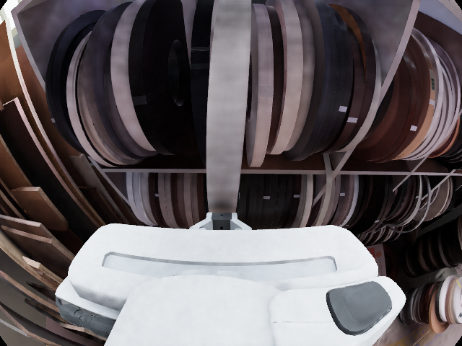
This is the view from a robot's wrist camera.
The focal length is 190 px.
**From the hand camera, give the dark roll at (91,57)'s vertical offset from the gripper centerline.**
up 21.4 centimetres

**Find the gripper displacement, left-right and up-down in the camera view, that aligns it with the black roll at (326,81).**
right 13.7 centimetres; up 15.6 centimetres

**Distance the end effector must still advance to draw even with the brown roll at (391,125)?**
15.2 centimetres

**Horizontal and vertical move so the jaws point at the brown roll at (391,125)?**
right 35.2 centimetres; up 11.1 centimetres

